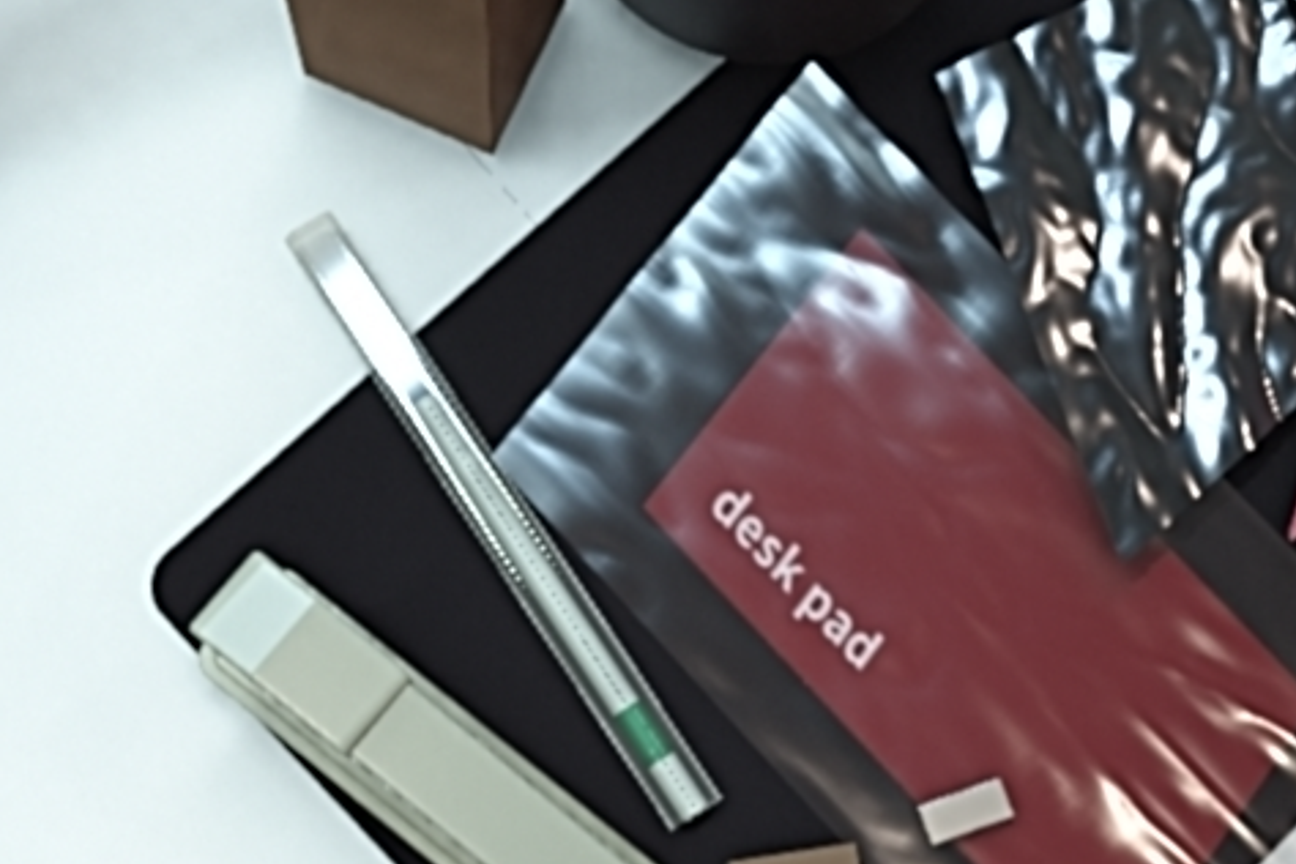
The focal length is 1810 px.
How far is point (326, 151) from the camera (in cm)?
56.5
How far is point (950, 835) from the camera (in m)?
0.53
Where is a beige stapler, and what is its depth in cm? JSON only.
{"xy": [321, 704], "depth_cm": 47.4}
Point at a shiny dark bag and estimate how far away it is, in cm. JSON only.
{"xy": [1196, 190], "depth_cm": 55.8}
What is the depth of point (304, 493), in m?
0.55
